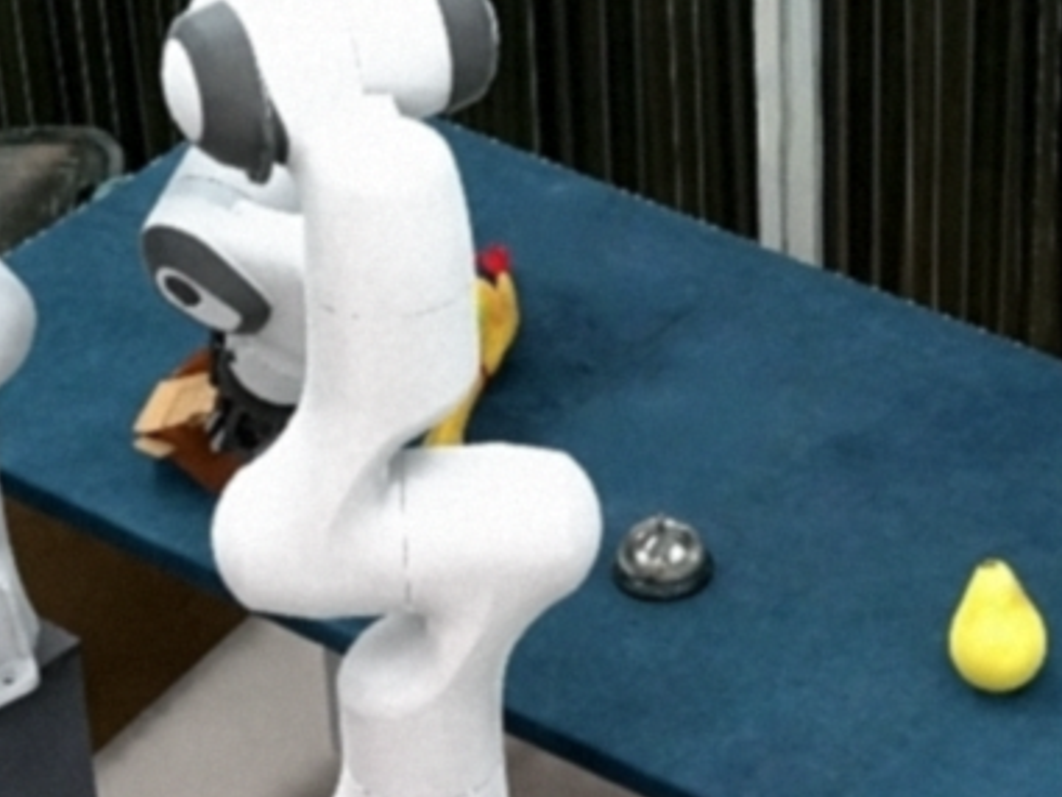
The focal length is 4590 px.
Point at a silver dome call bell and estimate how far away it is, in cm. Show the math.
Position in the image: (664, 558)
Endpoints: (628, 532), (692, 596)
Size in the image = sqrt((692 - 628)^2 + (596 - 532)^2) = 91 px
Real size ≈ 7.0 cm
Distance = focal length * real size / size in the image = 4590 * 7.0 / 91 = 353.1 cm
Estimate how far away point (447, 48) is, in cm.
294.3
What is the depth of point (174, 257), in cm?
328.3
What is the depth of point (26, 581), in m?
4.348
